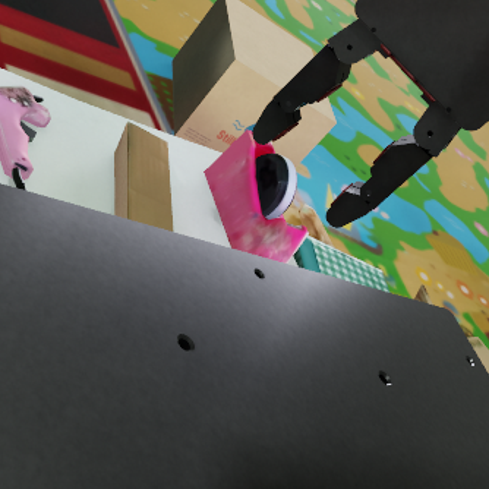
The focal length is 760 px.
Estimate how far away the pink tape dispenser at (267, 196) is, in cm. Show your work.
Actual size: about 11.0 cm
Edges: (219, 214), (297, 186)
Size in pixels = sqrt((297 - 219)^2 + (214 - 186)^2) = 83 px
Distance = focal length * actual size / size in pixels = 760 * 11.0 / 83 = 100.7 cm
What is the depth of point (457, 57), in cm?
73.1
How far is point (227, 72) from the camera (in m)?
1.448
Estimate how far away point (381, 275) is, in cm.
138.2
